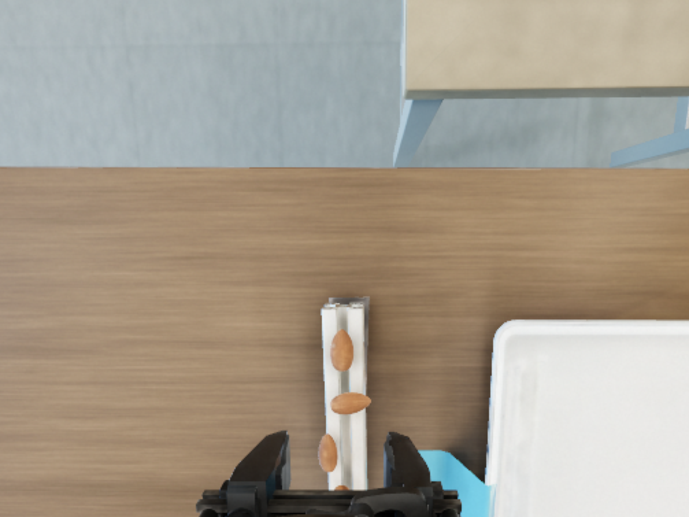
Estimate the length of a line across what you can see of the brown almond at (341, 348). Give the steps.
Real size ≈ 2.0 cm
Edge pixels: (341, 329), (341, 371)
Size in the image = 371 - 329 = 42 px
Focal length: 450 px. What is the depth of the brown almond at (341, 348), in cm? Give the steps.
Depth = focal length · real size / size in the image = 450 · 2.0 / 42 = 21.4 cm
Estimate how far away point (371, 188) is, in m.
0.224
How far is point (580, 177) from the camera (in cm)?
22.1
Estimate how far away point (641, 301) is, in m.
0.233
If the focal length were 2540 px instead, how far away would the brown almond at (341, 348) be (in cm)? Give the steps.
Depth = focal length · real size / size in the image = 2540 · 2.0 / 42 = 121.0 cm
